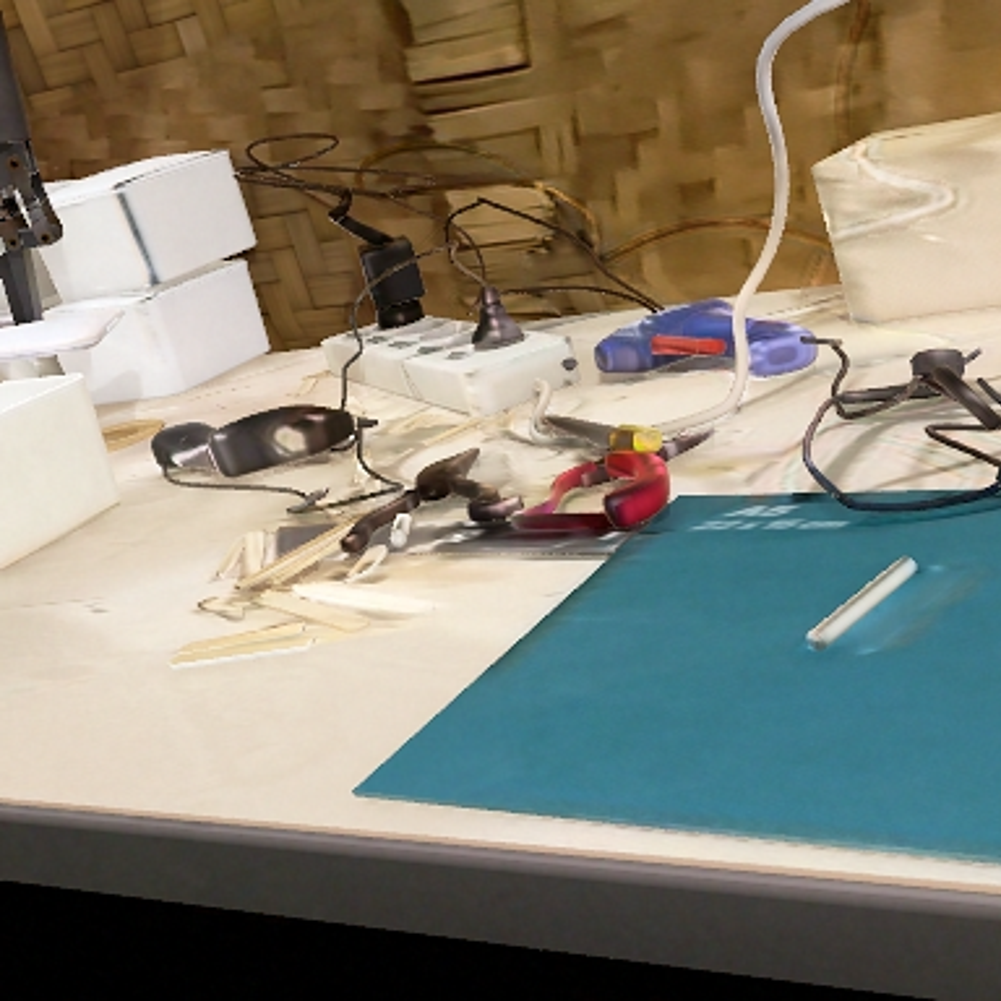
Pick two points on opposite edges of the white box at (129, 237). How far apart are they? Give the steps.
Physical size ~ 15.9 cm
Edges: (44, 263), (244, 204)
Size in pixels = sqrt((244 - 44)**2 + (263 - 204)**2) = 209 px
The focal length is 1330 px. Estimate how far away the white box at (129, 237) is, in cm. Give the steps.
Distance from the camera = focal length * physical size / size in pixels = 1330 * 15.9 / 209 = 101.2 cm
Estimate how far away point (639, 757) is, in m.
0.381
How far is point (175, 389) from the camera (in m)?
1.031
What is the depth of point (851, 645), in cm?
41.7
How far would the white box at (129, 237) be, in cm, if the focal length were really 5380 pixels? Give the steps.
Distance from the camera = focal length * physical size / size in pixels = 5380 * 15.9 / 209 = 409.3 cm
